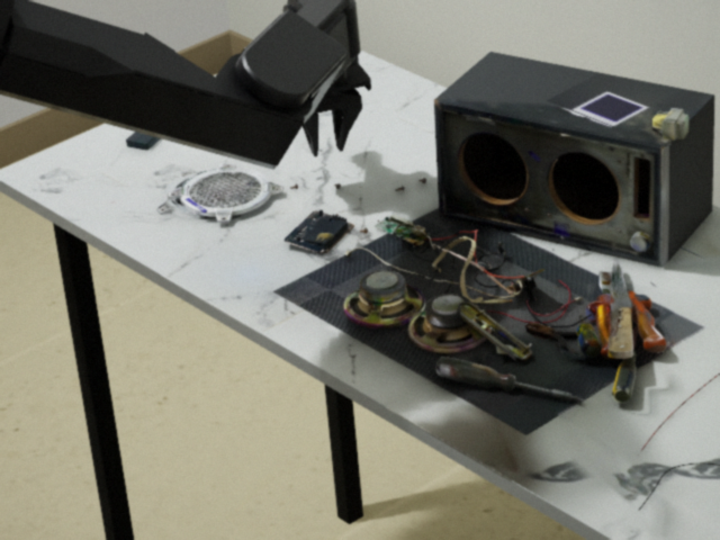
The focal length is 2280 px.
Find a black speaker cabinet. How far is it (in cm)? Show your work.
Pixel: (564, 183)
Opposite edges: (435, 132), (713, 185)
Size in the image = sqrt((713 - 435)^2 + (185 - 132)^2) = 283 px
Actual size ≈ 32.5 cm
Depth = focal length * actual size / size in the image = 2280 * 32.5 / 283 = 261.8 cm
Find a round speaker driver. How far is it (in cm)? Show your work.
Pixel: (381, 288)
Opposite edges: (365, 326), (404, 280)
Size in the image = sqrt((404 - 365)^2 + (326 - 280)^2) = 60 px
Actual size ≈ 6.8 cm
Depth = focal length * actual size / size in the image = 2280 * 6.8 / 60 = 258.4 cm
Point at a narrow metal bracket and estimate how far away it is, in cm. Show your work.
Pixel: (516, 354)
Opposite edges: (457, 309), (528, 358)
Size in the image = sqrt((528 - 457)^2 + (358 - 309)^2) = 86 px
Actual size ≈ 9.4 cm
Depth = focal length * actual size / size in the image = 2280 * 9.4 / 86 = 249.2 cm
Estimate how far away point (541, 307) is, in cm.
251.0
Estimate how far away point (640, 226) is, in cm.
255.6
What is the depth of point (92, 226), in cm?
274.0
